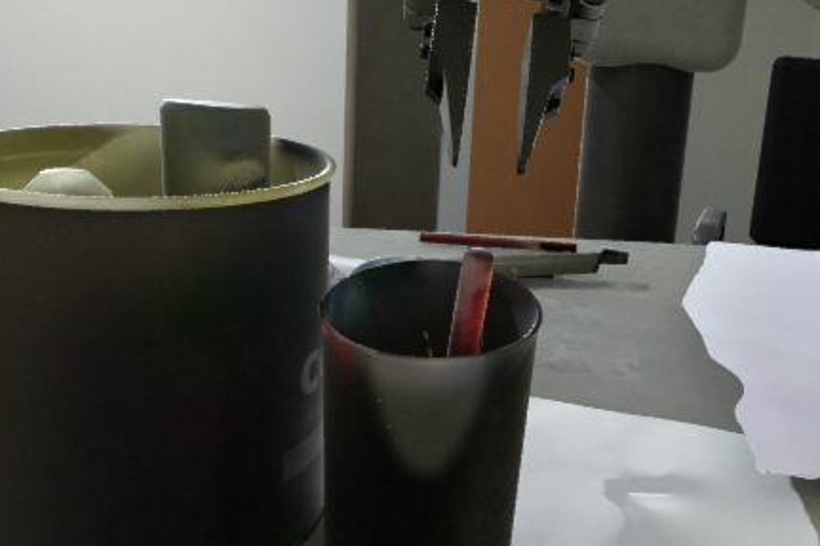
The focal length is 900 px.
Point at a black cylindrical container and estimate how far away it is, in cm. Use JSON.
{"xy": [444, 436], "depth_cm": 25.9}
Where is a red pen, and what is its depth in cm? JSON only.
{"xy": [470, 282], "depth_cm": 24.6}
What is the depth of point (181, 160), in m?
0.309
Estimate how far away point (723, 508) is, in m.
0.376
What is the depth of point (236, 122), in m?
0.309
